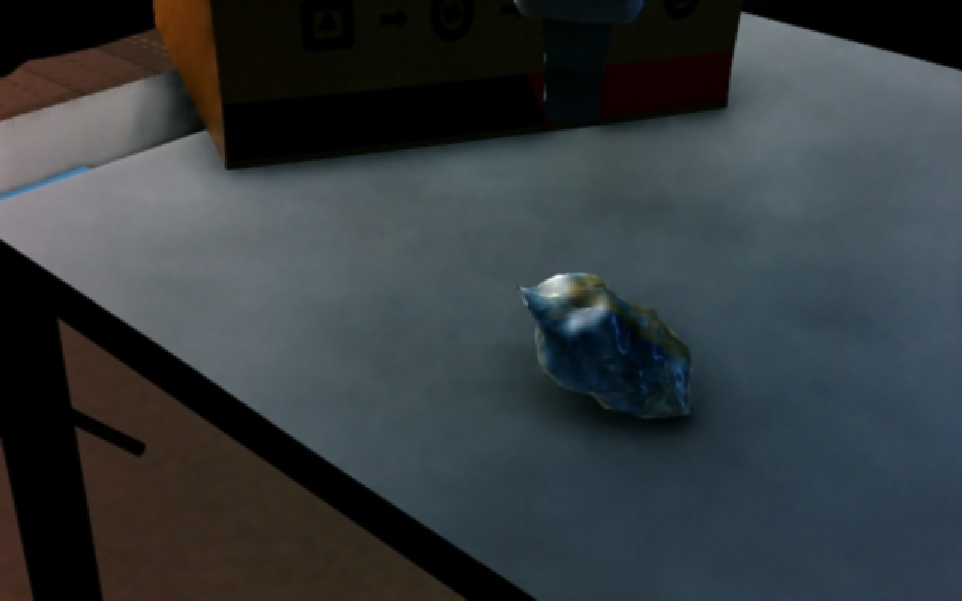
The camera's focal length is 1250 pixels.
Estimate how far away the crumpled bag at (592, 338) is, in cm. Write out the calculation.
True size ≈ 6.4 cm
Edge pixels: (524, 303), (689, 388)
Apparent size = sqrt((689 - 524)^2 + (388 - 303)^2) = 186 px
Depth = focal length * true size / apparent size = 1250 * 6.4 / 186 = 43.0 cm
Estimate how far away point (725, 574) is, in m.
0.372
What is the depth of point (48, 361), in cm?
66.1
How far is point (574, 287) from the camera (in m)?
0.427
